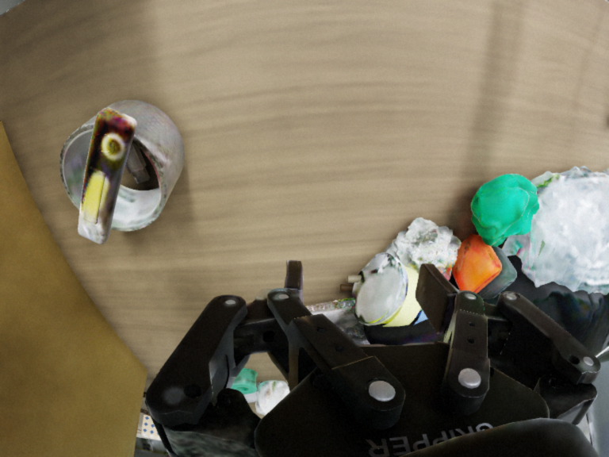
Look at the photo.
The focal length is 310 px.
The actual distance between the spot at <596, 182> and the rectangular bar at <106, 151> is close to 419 millimetres.
The real-world distance between the spot at <575, 356> and the spot at <457, 203> is approximately 220 millimetres.
The rectangular bar at <106, 151> appears at a camera distance of 151 millimetres.
The z-distance from the camera to the spot at <231, 374> is 98 millimetres.
Measured point to point, the spot at <502, 385> and the spot at <106, 423> are 456 millimetres apart.
Going straight from the spot at <231, 374> to the spot at <440, 158> covers 228 millimetres.
The camera sees the spot at <106, 423> at a depth of 304 millimetres.
